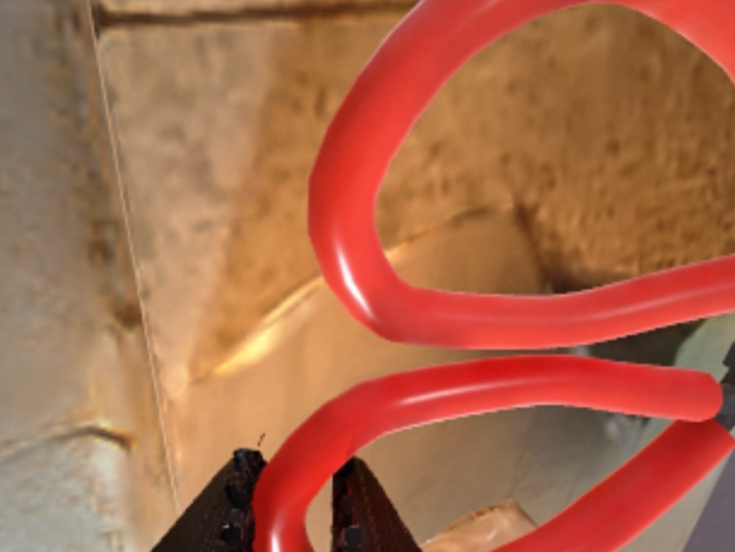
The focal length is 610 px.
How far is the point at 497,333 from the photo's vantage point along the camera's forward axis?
0.272 feet

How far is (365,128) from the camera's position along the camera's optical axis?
0.062 meters

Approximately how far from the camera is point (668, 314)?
9.8cm

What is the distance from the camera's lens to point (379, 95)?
61 mm

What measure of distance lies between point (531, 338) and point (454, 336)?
0.044 feet

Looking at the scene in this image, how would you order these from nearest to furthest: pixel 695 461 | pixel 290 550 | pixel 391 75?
pixel 391 75 → pixel 290 550 → pixel 695 461

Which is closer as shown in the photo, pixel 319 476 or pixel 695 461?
pixel 319 476

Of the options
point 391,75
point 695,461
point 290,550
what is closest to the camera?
point 391,75

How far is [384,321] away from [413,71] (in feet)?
0.093

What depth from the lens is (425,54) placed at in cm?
6.1

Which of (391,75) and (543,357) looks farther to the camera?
(543,357)

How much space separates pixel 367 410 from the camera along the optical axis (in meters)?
0.079

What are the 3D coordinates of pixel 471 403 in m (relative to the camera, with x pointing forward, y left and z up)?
(0.086, -0.014, -0.018)

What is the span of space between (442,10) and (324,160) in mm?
18

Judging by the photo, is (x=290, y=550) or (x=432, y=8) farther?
(x=290, y=550)

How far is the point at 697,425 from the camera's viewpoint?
0.125 m

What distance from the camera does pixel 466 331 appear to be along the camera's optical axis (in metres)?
0.080

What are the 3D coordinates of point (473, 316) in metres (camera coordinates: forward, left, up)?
(0.080, -0.013, -0.005)

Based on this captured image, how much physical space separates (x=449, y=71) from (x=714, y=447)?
0.098m

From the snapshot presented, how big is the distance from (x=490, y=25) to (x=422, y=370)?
0.045 m

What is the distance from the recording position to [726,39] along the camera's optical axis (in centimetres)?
8.0

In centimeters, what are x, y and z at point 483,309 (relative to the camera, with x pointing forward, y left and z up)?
(8.1, -1.5, -0.4)
